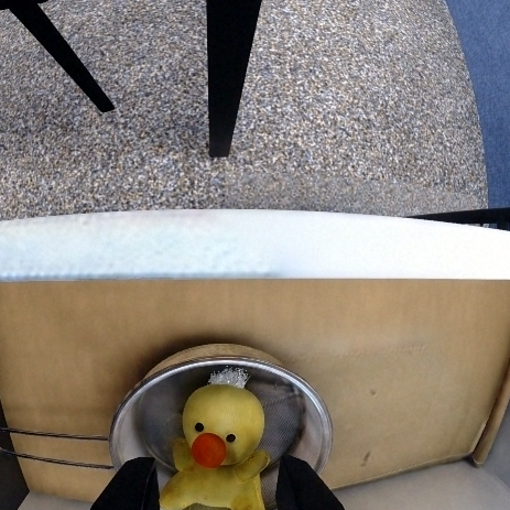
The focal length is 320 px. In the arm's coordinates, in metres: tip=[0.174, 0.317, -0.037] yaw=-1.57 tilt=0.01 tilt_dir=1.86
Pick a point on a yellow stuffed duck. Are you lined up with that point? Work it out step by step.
Yellow stuffed duck: at (219, 413)
Spot straight below the gripper: (217, 461)
Error right in the picture ≈ 0.001 m
Error up in the picture ≈ 0.023 m
Picture right, in the arm's axes = (cos(yaw), sin(yaw)) = (cos(-1.57), sin(-1.57)) = (0.001, -1.000)
Picture up, in the arm's axes = (-sin(yaw), cos(yaw)) = (1.000, 0.001)
Move = error right · picture right + error up · picture up = 0.001 · (0.001, -1.000) + 0.023 · (1.000, 0.001) = (0.023, -0.001) m
New position = tip + move = (0.174, 0.317) + (0.023, -0.001) = (0.197, 0.316) m
Distance to move = √(0.023² + (-0.001)²) = 0.023 m
Lined up (within 0.02 m)? 0.023 ≥ 0.02, so no
